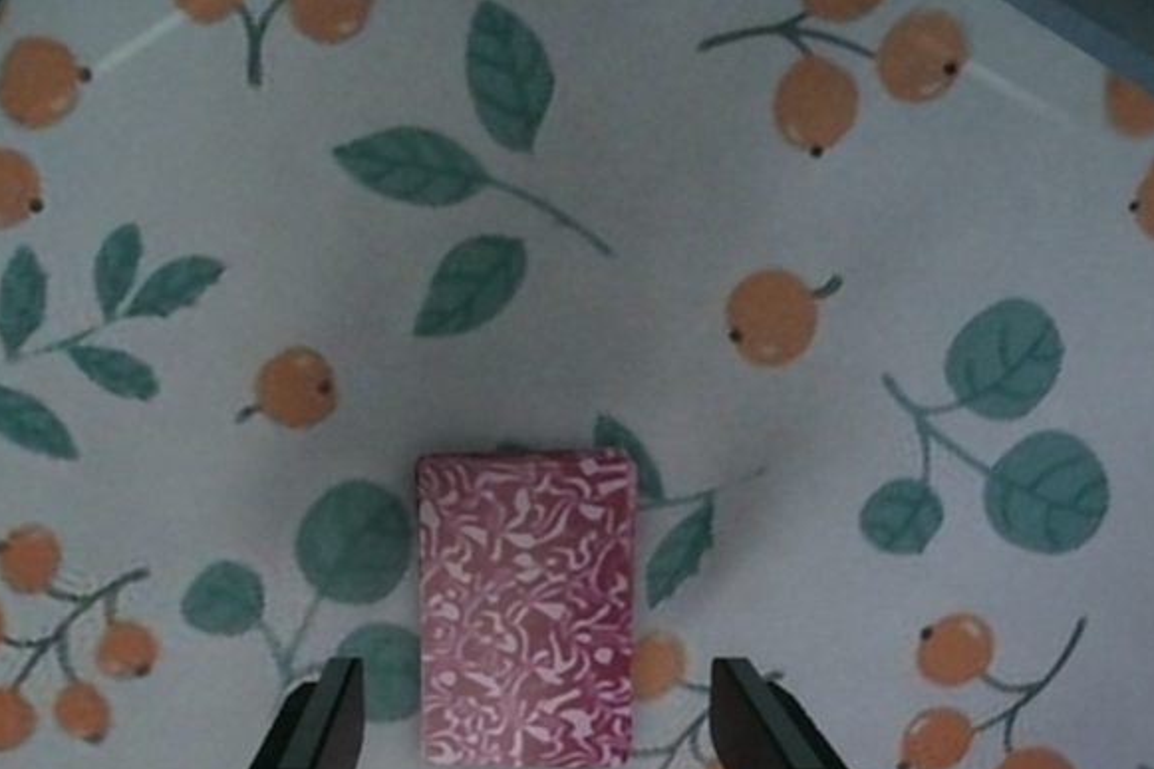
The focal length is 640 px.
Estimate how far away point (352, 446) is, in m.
0.17
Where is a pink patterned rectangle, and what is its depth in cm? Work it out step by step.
Location: (531, 607)
Opposite edges: (528, 459), (528, 767)
Span in pixels = 767 − 459 = 308 px
True span ≈ 8.7 cm
Distance = focal length × true span ÷ span in pixels = 640 × 8.7 ÷ 308 = 18.1 cm
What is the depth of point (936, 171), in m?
0.16
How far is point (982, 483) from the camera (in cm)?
17.4
